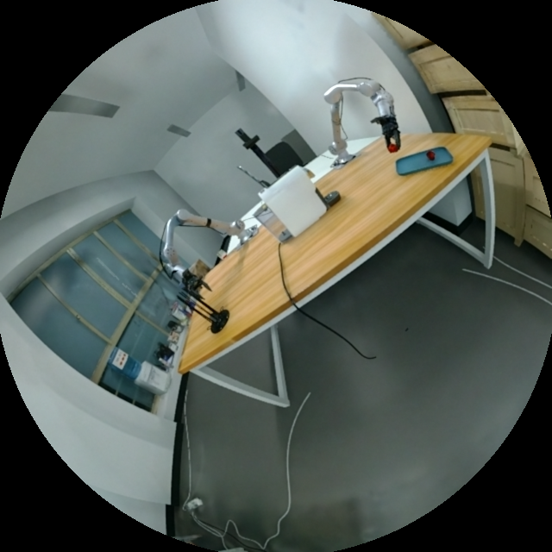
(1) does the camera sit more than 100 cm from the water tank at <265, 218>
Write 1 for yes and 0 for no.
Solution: 0
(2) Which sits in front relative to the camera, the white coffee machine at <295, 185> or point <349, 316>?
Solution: The white coffee machine at <295, 185>
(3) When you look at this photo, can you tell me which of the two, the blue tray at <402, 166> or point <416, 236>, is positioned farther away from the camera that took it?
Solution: Point <416, 236>
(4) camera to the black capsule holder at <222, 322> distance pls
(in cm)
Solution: 69.1 cm
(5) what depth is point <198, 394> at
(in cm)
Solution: 169.2 cm
